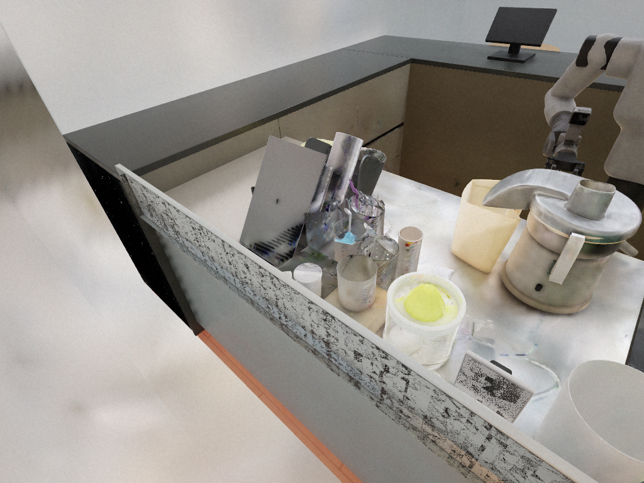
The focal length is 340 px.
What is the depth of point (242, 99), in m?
1.807
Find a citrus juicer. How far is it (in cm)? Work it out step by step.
Position in the image: (412, 305)
Edges: (390, 315), (462, 293)
Size in pixels = sqrt((462 - 390)**2 + (315 - 293)**2) = 75 px
Actual size ~ 15.7 cm
Distance = focal length * actual size / size in pixels = 340 * 15.7 / 75 = 71.2 cm
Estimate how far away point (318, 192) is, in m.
0.960
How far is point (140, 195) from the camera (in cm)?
123.8
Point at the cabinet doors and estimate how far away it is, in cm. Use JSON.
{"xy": [380, 110], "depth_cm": 226.0}
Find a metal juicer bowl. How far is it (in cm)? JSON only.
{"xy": [537, 233], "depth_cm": 77.1}
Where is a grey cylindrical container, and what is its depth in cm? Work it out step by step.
Position in the image: (358, 281)
Edges: (356, 254), (356, 311)
Size in pixels = 311 - 254 = 57 px
Actual size ~ 13.2 cm
Distance = focal length * actual size / size in pixels = 340 * 13.2 / 57 = 78.7 cm
